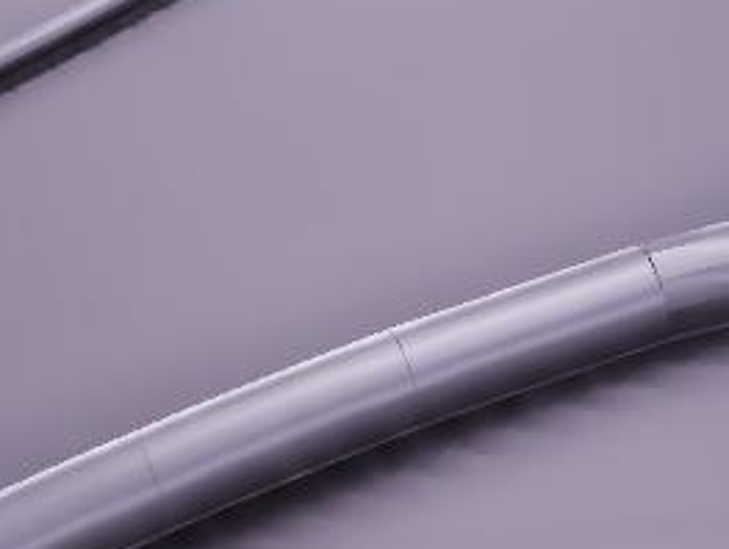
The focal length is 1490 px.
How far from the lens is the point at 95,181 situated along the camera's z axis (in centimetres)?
26.7

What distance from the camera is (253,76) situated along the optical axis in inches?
10.98

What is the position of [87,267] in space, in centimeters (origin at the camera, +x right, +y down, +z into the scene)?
(-4.6, -0.1, 25.1)

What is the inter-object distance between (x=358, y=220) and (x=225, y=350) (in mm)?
32

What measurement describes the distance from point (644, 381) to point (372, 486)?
4.1 centimetres

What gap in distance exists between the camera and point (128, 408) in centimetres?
22.6

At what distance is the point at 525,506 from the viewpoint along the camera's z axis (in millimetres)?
198

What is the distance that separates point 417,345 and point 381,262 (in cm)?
3.8

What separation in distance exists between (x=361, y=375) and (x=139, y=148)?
0.295 ft

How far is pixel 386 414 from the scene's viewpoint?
0.20 metres

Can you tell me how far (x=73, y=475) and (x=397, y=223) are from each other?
7.3 cm

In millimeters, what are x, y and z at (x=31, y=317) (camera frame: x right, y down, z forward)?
(-54, 7, 245)

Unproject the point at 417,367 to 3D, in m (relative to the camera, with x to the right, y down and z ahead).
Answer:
(0.007, 0.012, 0.200)

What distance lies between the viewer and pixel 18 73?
0.972ft

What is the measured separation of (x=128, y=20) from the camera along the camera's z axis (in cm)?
30.1

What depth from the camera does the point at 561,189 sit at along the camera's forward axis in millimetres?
239

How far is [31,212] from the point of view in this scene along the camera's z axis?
0.27 m
